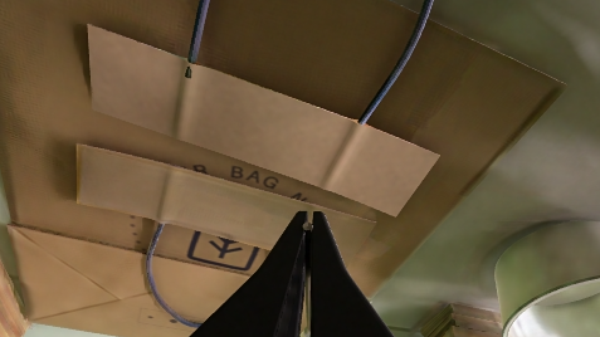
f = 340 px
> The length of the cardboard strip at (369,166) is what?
15.9 centimetres.
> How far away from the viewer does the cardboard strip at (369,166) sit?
17.0 centimetres.
